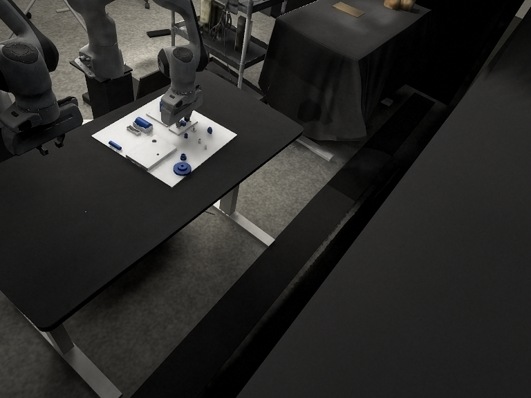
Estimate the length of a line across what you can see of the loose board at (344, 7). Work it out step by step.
True span ≈ 19.9 cm
Edge pixels: (335, 4), (361, 15)
Span in the image = √((361 − 335)² + (15 − 4)²) = 28 px
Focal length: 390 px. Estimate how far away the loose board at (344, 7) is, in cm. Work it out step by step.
Distance from the camera = focal length × true span ÷ span in the image = 390 × 19.9 ÷ 28 = 277.2 cm
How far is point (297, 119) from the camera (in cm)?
264.0
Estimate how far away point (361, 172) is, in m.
2.718
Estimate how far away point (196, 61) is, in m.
1.397
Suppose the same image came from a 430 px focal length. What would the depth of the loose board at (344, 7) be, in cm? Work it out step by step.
Distance from the camera = focal length × true span ÷ span in the image = 430 × 19.9 ÷ 28 = 305.6 cm
